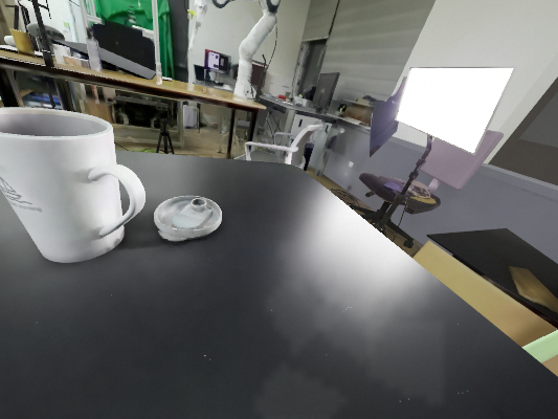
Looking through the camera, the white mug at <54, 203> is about 15.2 centimeters away.
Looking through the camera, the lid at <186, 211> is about 28.7 centimeters away.
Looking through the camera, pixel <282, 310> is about 20.5 centimeters away.
